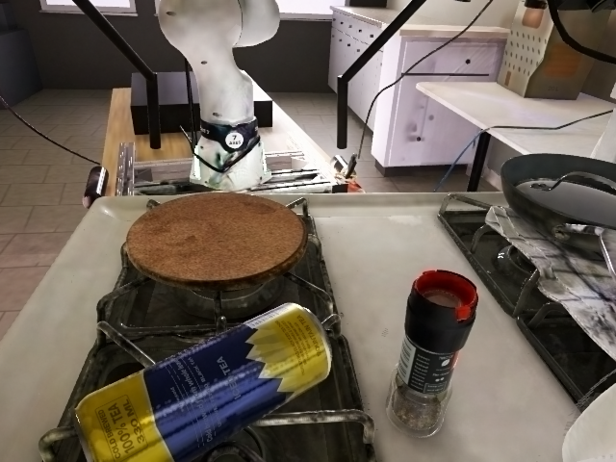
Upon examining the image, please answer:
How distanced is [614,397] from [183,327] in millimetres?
365

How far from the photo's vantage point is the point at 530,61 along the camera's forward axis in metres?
1.976

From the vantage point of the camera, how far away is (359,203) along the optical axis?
62.5cm

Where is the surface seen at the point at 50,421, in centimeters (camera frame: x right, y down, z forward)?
(-18.5, 13.7, 31.3)

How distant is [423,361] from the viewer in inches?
10.92

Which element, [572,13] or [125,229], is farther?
[572,13]

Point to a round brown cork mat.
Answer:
(181,232)

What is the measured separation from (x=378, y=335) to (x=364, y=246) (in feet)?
0.493

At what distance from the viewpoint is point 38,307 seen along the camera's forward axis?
395mm

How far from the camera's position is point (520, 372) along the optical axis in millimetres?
369

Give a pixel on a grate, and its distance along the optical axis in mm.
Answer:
(532, 322), 409 mm

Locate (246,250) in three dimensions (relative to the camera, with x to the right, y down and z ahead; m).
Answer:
(-0.060, 0.020, 0.430)

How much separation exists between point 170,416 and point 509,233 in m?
0.406

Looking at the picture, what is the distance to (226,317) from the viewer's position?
0.448 m

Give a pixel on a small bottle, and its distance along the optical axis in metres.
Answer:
(422, 410), 0.294 metres

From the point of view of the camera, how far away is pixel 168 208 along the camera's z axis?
1.626ft

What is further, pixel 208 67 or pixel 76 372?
pixel 208 67

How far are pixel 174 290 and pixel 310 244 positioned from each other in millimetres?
165

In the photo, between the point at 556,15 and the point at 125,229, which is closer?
the point at 556,15

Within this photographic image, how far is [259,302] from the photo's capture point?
466mm
